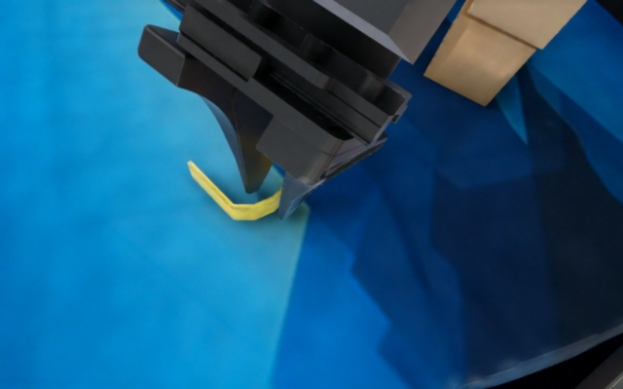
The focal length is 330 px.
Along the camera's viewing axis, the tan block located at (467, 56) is 10.3 inches out.
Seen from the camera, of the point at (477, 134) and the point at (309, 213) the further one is the point at (477, 134).
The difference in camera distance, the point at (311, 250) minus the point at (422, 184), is -1.3 inches.
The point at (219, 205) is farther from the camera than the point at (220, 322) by 1.2 inches.
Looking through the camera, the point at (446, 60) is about 10.8 inches away.
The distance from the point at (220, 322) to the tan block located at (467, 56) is 10.3 inches.
